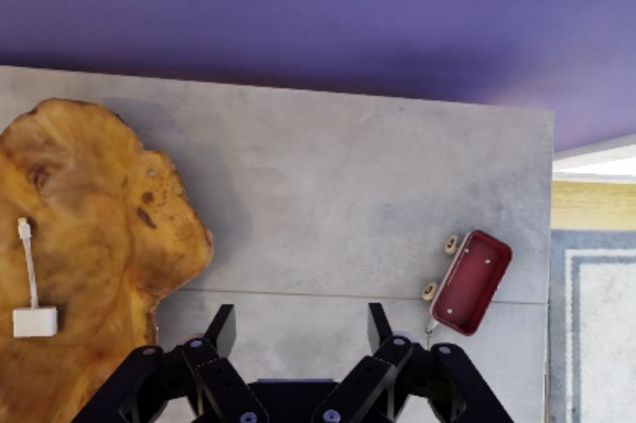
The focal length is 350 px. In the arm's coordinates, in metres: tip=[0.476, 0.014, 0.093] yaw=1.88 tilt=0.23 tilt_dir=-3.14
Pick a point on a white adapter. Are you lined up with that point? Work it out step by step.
White adapter: at (26, 321)
Going straight down, the gripper lands at: (297, 270)
Error right in the picture ≈ -0.259 m
Error up in the picture ≈ -0.043 m
Picture right, in the arm's axes = (cos(yaw), sin(yaw)) = (cos(1.88), sin(1.88)) = (-0.304, 0.953)
Picture up, in the arm's axes = (-sin(yaw), cos(yaw)) = (-0.953, -0.304)
Move = error right * picture right + error up * picture up = -0.259 * (-0.304, 0.953) + (-0.043) * (-0.953, -0.304) = (0.120, -0.234) m
Goal = tip + move = (0.476, 0.014) + (0.120, -0.234) = (0.596, -0.220) m
Distance to move = sqrt(0.120^2 + (-0.234)^2) = 0.263 m
Lined up (within 0.02 m)? 0.263 >= 0.02, so no
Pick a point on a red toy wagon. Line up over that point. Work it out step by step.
Red toy wagon: at (449, 300)
Going straight down, the gripper lands at: (297, 270)
Error right in the picture ≈ 0.157 m
Error up in the picture ≈ -0.028 m
Picture right, in the arm's axes = (cos(yaw), sin(yaw)) = (cos(1.88), sin(1.88)) = (-0.304, 0.953)
Picture up, in the arm's axes = (-sin(yaw), cos(yaw)) = (-0.953, -0.304)
Move = error right * picture right + error up * picture up = 0.157 * (-0.304, 0.953) + (-0.028) * (-0.953, -0.304) = (-0.021, 0.158) m
Goal = tip + move = (0.476, 0.014) + (-0.021, 0.158) = (0.455, 0.172) m
Distance to move = sqrt((-0.021)^2 + 0.158^2) = 0.159 m
Lined up before the move (within 0.02 m)? 0.159 >= 0.02, so no
